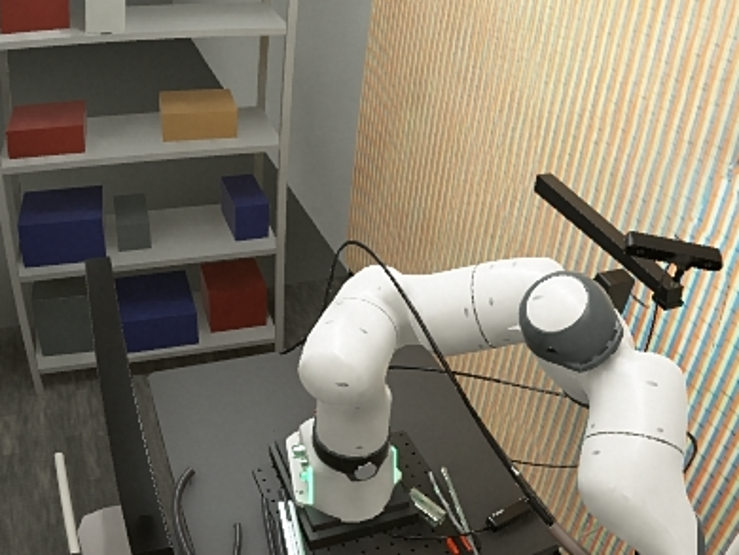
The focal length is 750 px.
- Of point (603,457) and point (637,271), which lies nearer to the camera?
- Point (603,457) is nearer.
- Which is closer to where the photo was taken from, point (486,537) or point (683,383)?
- Point (683,383), I think.
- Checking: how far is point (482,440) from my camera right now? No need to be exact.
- 142 cm from the camera.
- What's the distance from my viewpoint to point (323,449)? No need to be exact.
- 111 cm.
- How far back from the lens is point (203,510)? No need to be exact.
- About 122 cm from the camera.
